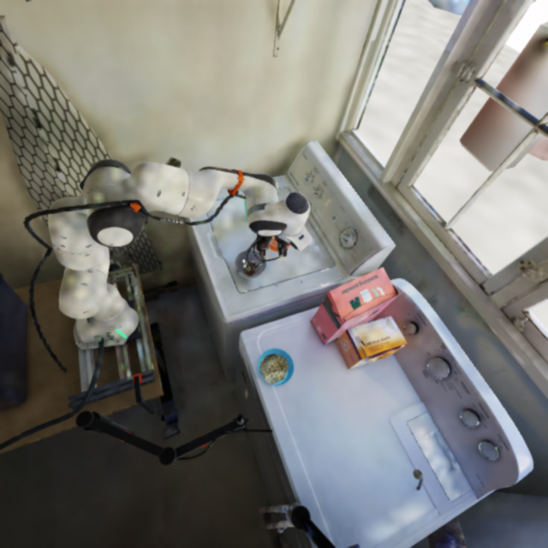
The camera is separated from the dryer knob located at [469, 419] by 890 mm.
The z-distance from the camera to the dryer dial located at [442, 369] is 953 mm.
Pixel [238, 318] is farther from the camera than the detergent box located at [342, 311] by 214 mm.
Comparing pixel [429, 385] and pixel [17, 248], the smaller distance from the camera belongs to pixel [429, 385].
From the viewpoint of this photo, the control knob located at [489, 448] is 851 mm away.
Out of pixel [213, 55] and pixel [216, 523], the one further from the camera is pixel [216, 523].
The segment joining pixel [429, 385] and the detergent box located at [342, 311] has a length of 414 mm.
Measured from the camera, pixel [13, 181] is 1124 mm away.
